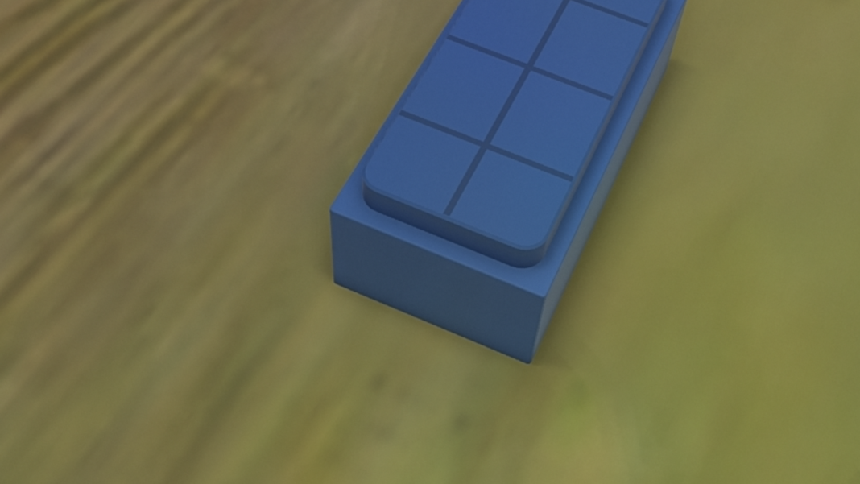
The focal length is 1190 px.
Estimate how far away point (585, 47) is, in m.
0.175
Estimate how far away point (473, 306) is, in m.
0.165
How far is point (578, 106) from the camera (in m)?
0.169
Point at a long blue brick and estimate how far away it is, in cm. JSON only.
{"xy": [461, 171], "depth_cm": 16.0}
